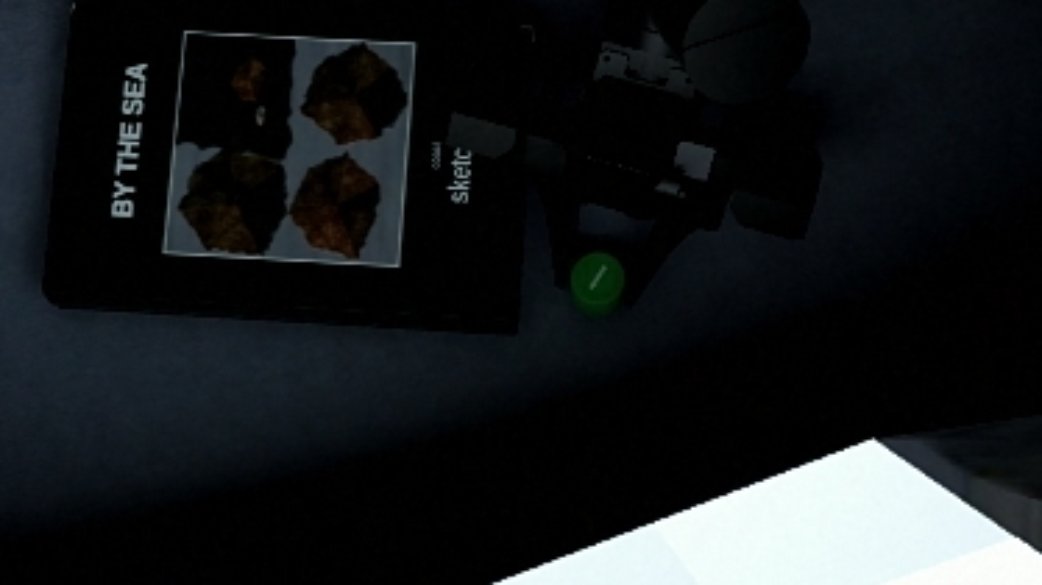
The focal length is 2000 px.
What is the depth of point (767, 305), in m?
1.053
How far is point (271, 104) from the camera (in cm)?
105.5
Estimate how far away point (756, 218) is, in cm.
96.8
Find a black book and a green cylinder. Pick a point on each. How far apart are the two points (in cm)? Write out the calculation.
Black book: pixel (344, 176), depth ≈ 104.5 cm
Green cylinder: pixel (592, 299), depth ≈ 103.0 cm
Offset in the image plane ≈ 14.4 cm
Depth offset = 104.5 - 103.0 = 1.5 cm
Distance = sqrt(offset in the image plane^2 + depth offset^2) = sqrt(14.4^2 + 1.5^2) = 14.5 cm
